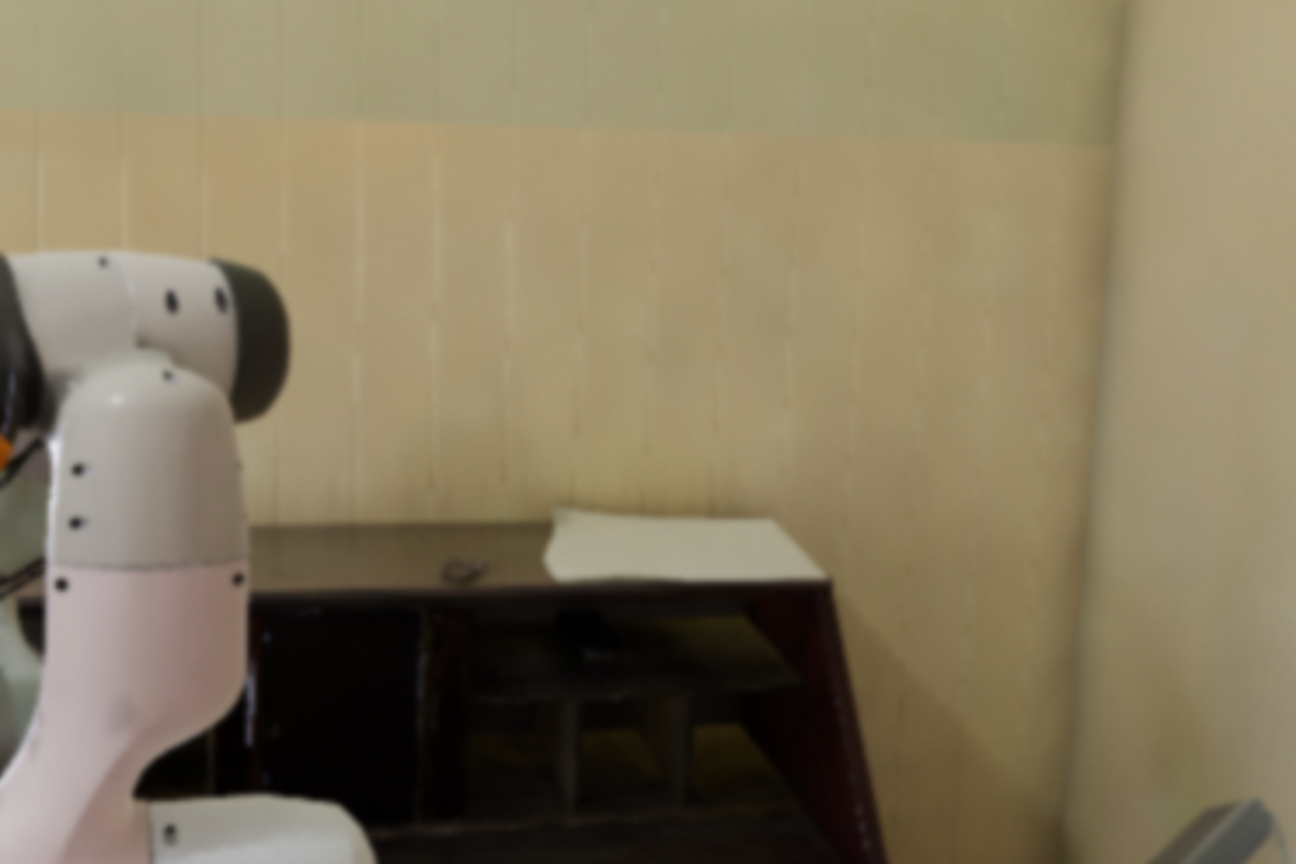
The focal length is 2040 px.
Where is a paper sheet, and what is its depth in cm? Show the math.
Location: (708, 552)
Edge pixels: (551, 543), (811, 559)
Apparent size = sqrt((811 - 551)^2 + (559 - 543)^2) = 260 px
Real size: about 28.3 cm
Distance = focal length * real size / apparent size = 2040 * 28.3 / 260 = 222.0 cm
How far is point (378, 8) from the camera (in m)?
2.21
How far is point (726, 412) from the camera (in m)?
2.40
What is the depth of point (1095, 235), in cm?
249.4
